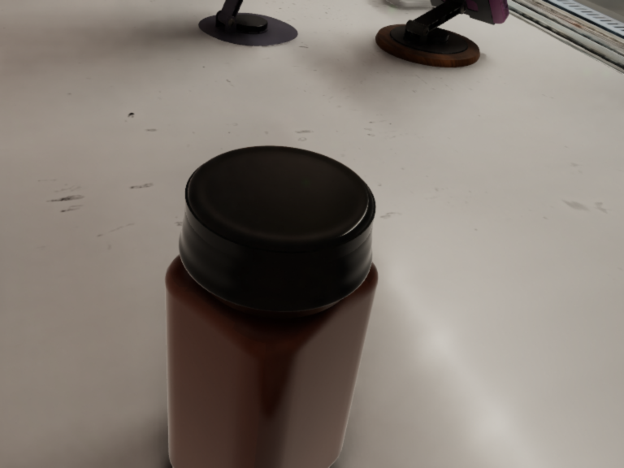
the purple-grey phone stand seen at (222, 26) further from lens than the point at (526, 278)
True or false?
True.
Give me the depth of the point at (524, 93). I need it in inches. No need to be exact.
Approximately 19 inches.
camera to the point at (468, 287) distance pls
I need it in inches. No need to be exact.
Approximately 11 inches.
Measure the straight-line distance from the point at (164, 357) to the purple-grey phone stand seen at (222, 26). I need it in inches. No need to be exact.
Approximately 15 inches.
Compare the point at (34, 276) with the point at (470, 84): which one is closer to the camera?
The point at (34, 276).
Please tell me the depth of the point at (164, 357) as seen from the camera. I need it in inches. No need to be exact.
Approximately 9 inches.
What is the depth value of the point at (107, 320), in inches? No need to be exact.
Approximately 9 inches.
